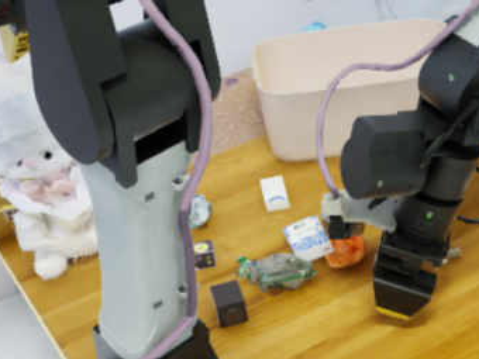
the dark brown block_width (inches): 1.3
farther object (the small white box at pixel (x=272, y=192) | the dark brown block): small white box
